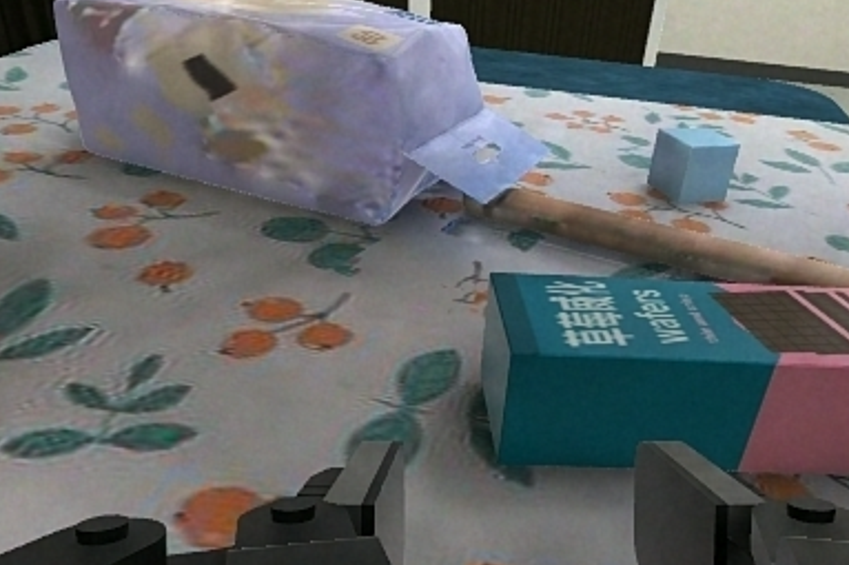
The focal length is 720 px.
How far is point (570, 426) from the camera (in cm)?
22.5
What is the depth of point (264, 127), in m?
0.373
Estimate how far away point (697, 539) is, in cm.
9.4
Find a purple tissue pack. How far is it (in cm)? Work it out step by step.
Location: (222, 91)
Edge pixels: (58, 35), (544, 157)
Size in pixels = √((544 - 58)² + (157 - 35)²) = 501 px
Real size ≈ 27.9 cm
Depth = focal length × real size / size in pixels = 720 × 27.9 / 501 = 40.1 cm
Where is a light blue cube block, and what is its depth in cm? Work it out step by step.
Location: (690, 158)
Edge pixels: (652, 156), (731, 174)
Size in pixels = √((731 - 652)² + (174 - 156)²) = 81 px
Real size ≈ 4.8 cm
Depth = focal length × real size / size in pixels = 720 × 4.8 / 81 = 42.7 cm
